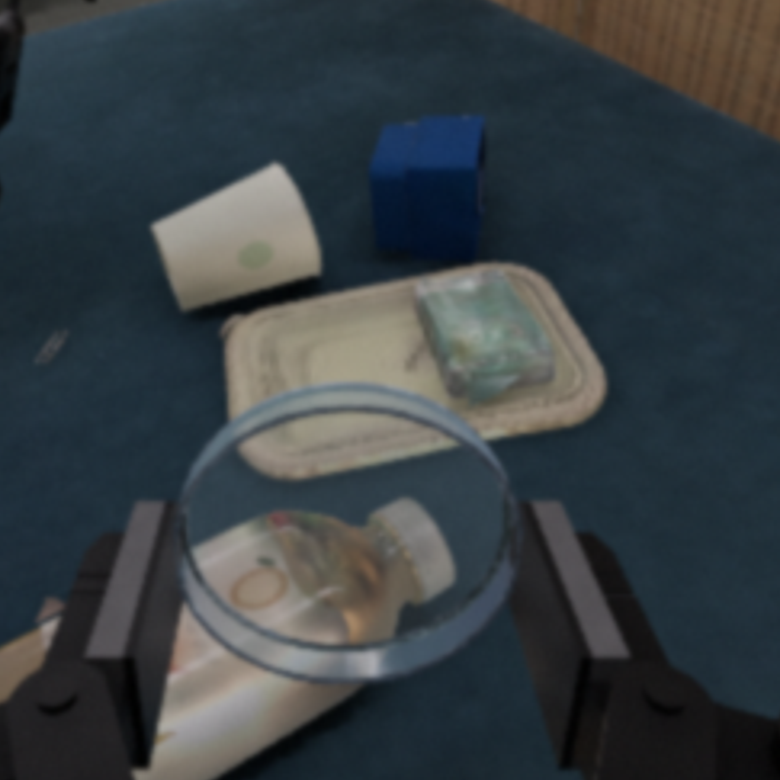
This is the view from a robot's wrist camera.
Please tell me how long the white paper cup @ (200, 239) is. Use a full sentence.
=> The longest side of the white paper cup @ (200, 239) is approximately 8.3cm.
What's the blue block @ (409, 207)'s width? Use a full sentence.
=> The physical width of the blue block @ (409, 207) comes out to 6.6cm.
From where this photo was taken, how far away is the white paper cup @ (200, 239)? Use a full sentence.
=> The white paper cup @ (200, 239) lies at roughly 44.1cm from the camera.
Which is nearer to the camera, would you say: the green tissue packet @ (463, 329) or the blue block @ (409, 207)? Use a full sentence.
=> Comparing the green tissue packet @ (463, 329) and the blue block @ (409, 207), the smaller distance from the camera belongs to the green tissue packet.
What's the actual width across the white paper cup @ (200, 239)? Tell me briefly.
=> The white paper cup @ (200, 239) is roughly 5.8cm across.
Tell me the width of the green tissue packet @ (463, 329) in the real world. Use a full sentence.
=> The span of the green tissue packet @ (463, 329) from edge to edge is 5.4cm.
